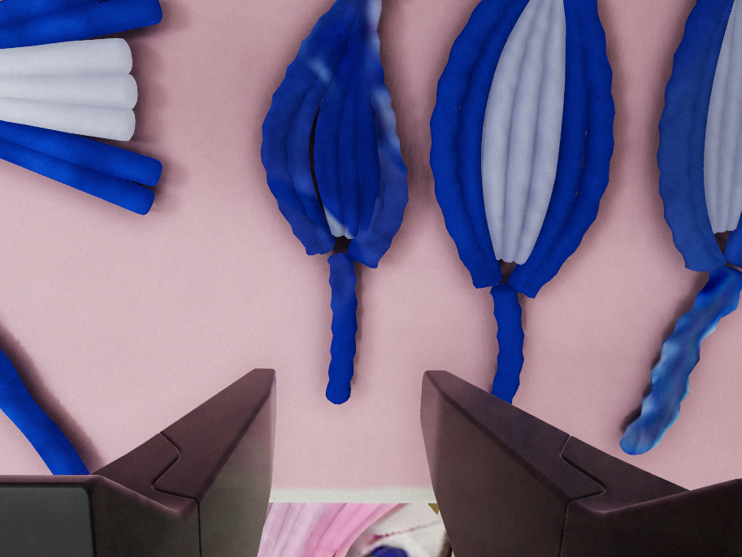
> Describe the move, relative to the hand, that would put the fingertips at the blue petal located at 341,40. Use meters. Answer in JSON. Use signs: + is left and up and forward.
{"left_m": 0.001, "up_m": 0.065, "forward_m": 0.024}
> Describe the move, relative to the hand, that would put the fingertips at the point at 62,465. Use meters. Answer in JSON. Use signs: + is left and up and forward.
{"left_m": 0.065, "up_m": -0.029, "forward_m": 0.024}
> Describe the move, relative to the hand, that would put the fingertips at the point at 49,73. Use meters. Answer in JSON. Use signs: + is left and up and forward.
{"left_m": 0.058, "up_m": 0.059, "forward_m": 0.024}
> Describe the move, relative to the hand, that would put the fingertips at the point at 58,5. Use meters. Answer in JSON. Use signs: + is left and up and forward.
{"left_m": 0.055, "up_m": 0.071, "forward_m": 0.024}
